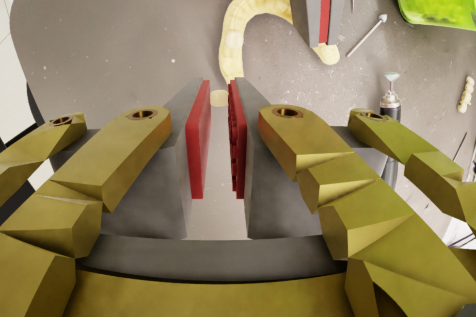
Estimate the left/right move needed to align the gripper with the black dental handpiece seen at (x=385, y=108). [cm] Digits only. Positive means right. 10.8
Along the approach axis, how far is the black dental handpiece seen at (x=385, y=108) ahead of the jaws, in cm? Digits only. 2.3
